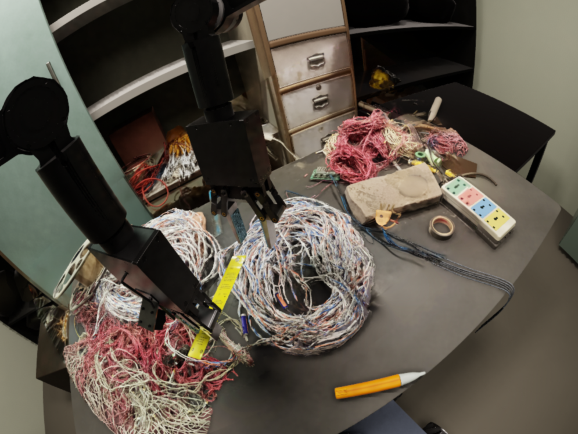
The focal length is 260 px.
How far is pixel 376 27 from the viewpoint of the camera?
107.4 cm

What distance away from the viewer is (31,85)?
0.348 ft

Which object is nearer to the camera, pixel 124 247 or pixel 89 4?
pixel 124 247

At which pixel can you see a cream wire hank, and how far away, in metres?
(144, 412), 0.341 metres

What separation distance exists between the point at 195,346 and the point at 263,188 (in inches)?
10.05

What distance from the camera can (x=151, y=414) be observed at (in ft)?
1.138

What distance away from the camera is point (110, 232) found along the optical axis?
188mm

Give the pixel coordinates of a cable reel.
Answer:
(82, 271)

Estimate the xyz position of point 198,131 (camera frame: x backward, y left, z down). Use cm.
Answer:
(-31.4, 11.7, -11.0)

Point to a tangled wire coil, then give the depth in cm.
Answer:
(347, 278), 45.5 cm

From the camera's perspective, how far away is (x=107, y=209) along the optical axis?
182 mm

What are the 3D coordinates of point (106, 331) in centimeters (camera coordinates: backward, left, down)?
(-47.4, 43.0, 26.9)

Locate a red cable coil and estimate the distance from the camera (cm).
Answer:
(143, 173), 100.6 cm

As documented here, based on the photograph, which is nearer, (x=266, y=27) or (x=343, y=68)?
(x=266, y=27)

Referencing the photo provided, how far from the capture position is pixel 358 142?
775 millimetres

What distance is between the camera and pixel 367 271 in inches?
19.12

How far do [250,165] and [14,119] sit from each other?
26.2cm

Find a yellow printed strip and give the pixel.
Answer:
(230, 290)

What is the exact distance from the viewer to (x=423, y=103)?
1089 mm

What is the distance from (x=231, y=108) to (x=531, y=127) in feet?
4.479

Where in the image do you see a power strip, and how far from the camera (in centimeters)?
(474,201), 51.9 centimeters

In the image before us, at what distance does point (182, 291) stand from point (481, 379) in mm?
1268

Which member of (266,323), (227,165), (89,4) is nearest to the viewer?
(227,165)
